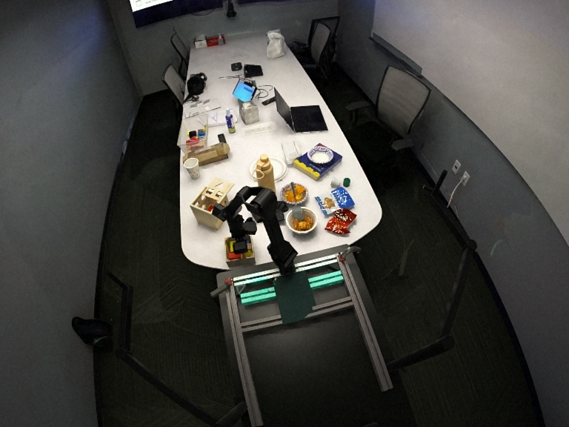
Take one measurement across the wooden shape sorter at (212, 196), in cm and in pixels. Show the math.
True size: about 25.7 cm
Edge pixels: (203, 224), (218, 178)
Apparent size = sqrt((218 - 203)^2 + (224 - 178)^2) = 48 px
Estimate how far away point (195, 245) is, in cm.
134.8
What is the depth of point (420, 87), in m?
1.871
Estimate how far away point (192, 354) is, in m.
1.689
